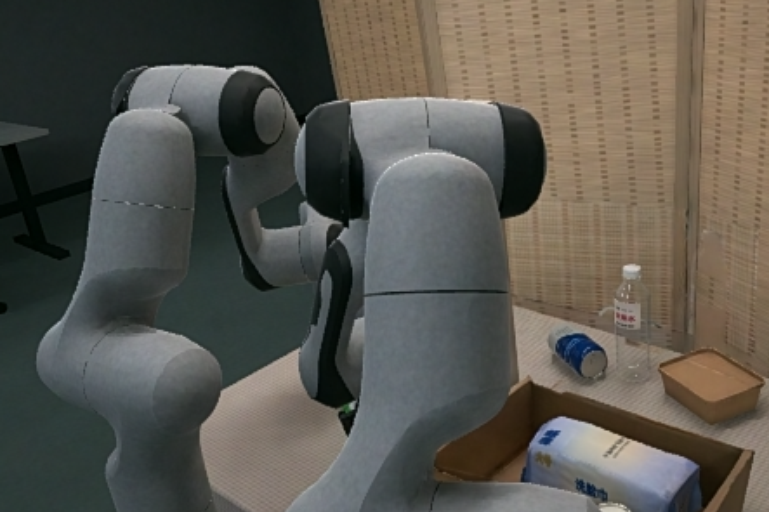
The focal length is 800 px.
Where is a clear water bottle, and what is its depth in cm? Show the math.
Position in the image: (627, 368)
Opposite edges: (614, 329), (650, 329)
Size in pixels = 650 − 614 = 36 px
True size ≈ 6.1 cm
Distance = focal length × true size / size in pixels = 800 × 6.1 / 36 = 135.6 cm
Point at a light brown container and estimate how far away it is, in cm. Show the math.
Position in the image: (698, 386)
Opposite edges: (668, 360), (750, 409)
Size in pixels = √((750 − 668)² + (409 − 360)²) = 96 px
True size ≈ 15.2 cm
Distance = focal length × true size / size in pixels = 800 × 15.2 / 96 = 126.7 cm
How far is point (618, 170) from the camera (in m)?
1.73
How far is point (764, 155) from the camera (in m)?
1.48
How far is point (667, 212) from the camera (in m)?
1.73
